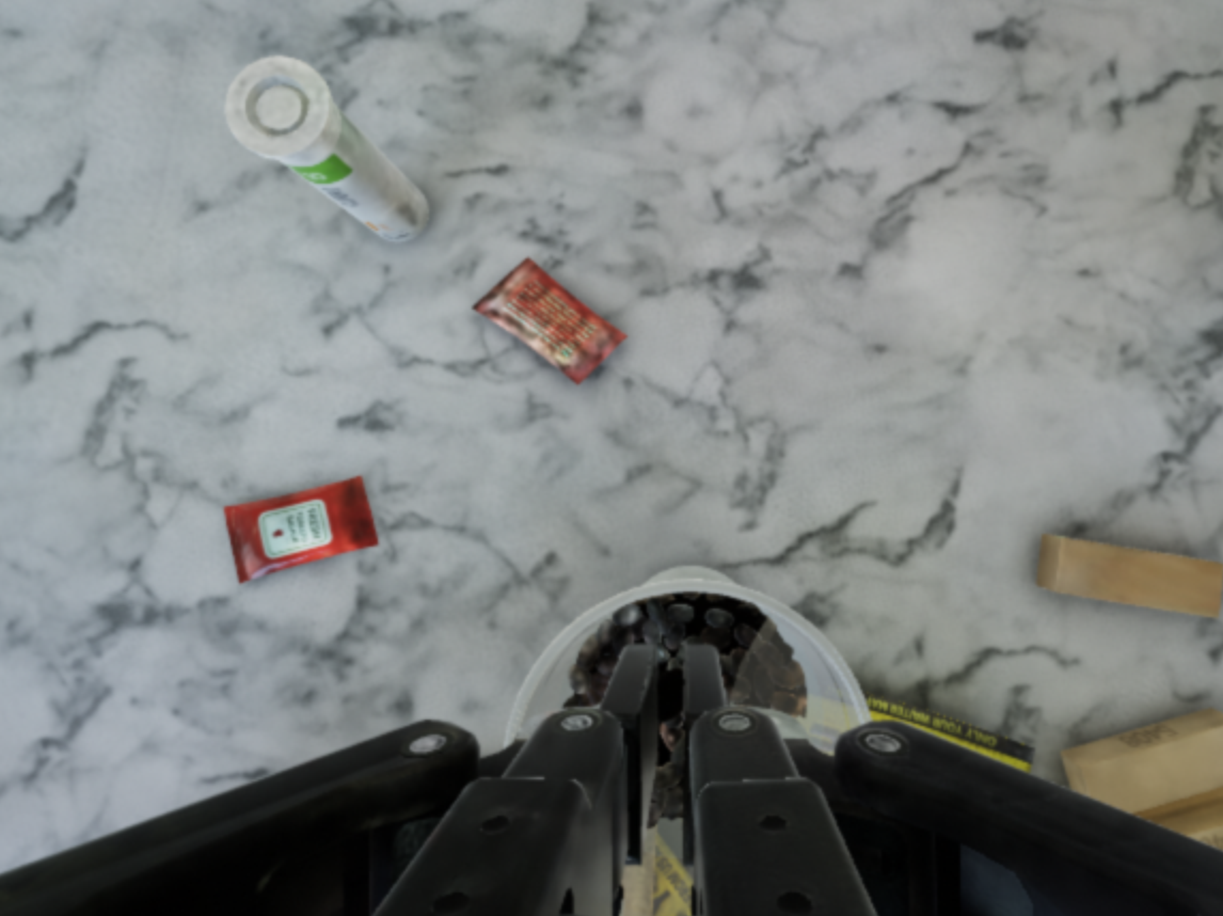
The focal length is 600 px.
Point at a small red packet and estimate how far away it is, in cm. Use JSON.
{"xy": [530, 306], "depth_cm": 27.6}
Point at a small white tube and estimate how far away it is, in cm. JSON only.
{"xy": [400, 206], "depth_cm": 26.0}
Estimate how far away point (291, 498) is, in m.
0.274
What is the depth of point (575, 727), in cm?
7.8
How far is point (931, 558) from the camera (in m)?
0.281
